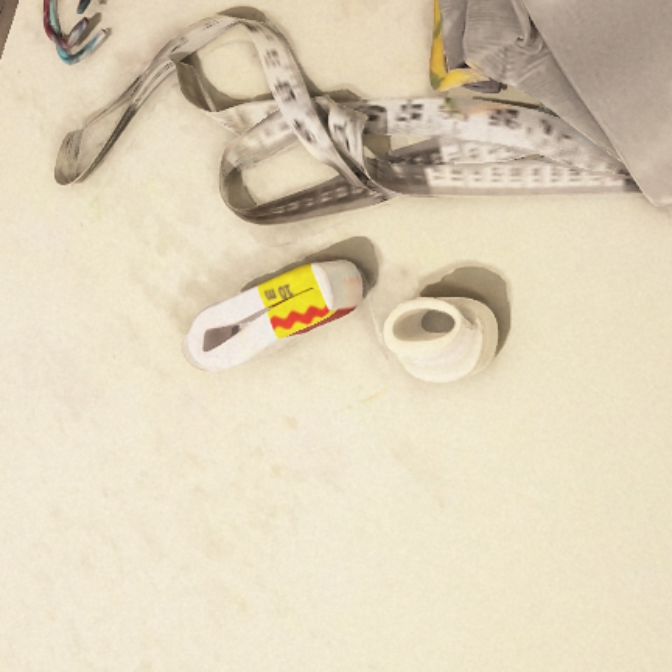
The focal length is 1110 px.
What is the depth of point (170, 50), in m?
0.647
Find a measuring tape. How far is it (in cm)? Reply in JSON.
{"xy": [479, 154], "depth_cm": 57.5}
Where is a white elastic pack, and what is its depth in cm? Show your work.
Pixel: (260, 321)
Edges: (183, 355), (360, 278)
Size in the image = sqrt((360 - 183)**2 + (355 - 278)**2) = 193 px
Real size ~ 11.0 cm
Distance from the camera = focal length * real size / size in the image = 1110 * 11.0 / 193 = 63.3 cm
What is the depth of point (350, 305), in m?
0.607
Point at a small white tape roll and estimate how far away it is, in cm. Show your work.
Pixel: (453, 349)
Edges: (384, 339), (497, 339)
Size in the image = 497 - 384 = 113 px
Real size ~ 6.1 cm
Distance from the camera = focal length * real size / size in the image = 1110 * 6.1 / 113 = 59.9 cm
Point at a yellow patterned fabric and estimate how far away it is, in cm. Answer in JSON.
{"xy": [461, 77], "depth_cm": 55.8}
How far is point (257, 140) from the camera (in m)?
0.631
